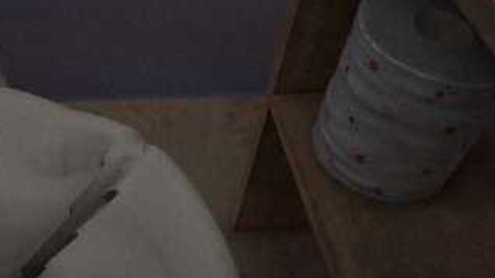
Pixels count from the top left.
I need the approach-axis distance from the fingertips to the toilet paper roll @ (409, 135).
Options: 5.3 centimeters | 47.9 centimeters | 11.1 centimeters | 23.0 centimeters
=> 23.0 centimeters
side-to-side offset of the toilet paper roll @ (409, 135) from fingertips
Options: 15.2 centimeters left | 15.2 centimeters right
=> 15.2 centimeters right
